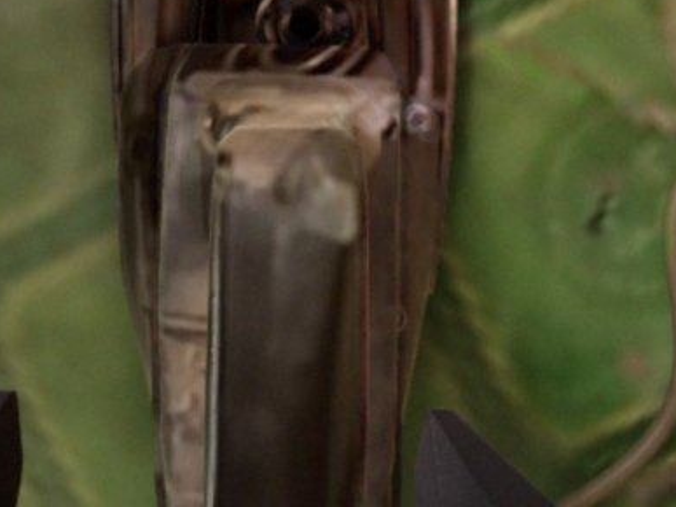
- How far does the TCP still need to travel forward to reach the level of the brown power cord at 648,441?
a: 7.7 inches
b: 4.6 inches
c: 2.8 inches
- b
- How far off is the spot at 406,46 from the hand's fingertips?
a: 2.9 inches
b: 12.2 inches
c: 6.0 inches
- c
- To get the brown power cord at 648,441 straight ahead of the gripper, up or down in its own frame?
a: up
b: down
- b
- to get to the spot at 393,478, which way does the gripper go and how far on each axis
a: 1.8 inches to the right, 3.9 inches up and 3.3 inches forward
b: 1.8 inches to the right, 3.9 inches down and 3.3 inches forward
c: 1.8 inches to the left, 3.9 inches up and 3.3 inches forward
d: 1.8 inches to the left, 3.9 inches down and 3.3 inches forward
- b
